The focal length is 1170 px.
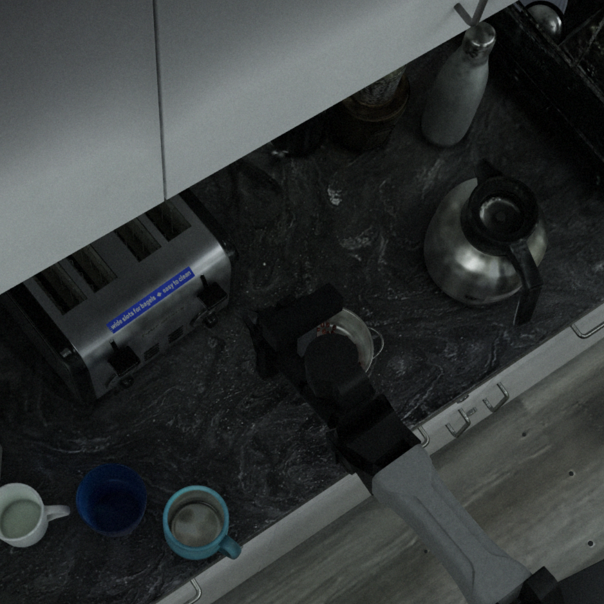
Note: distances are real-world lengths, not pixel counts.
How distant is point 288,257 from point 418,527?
56.6 cm

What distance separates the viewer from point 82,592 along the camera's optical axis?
1500 mm

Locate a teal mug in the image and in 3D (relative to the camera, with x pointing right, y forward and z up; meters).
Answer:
[185,520], at (-0.153, 1.534, -0.286)

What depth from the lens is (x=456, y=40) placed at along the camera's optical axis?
1.824 m

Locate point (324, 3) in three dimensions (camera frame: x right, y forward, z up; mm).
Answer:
(20, 1035, 263)

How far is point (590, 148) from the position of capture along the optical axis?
69.25 inches

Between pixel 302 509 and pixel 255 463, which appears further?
pixel 302 509

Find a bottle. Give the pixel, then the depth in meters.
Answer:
(436, 127), 1.705 meters

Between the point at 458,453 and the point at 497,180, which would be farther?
the point at 458,453

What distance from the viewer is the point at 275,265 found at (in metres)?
1.673

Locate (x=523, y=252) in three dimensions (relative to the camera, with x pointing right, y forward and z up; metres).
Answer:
(0.291, 1.537, 0.065)

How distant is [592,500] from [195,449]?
120.6 cm

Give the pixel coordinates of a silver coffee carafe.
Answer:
(485, 259)

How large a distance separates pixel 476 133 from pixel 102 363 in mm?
687

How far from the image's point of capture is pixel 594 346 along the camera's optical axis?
260.2 cm

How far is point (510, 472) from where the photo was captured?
2.490 metres

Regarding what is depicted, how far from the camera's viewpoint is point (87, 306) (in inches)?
56.38

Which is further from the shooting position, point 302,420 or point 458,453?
point 458,453

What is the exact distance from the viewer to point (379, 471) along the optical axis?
4.029 ft

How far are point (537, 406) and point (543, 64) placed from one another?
3.406 feet

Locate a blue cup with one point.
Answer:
[114,496]

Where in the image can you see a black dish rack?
(566, 108)

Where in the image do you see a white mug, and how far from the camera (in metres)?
(13, 519), 1.517 metres
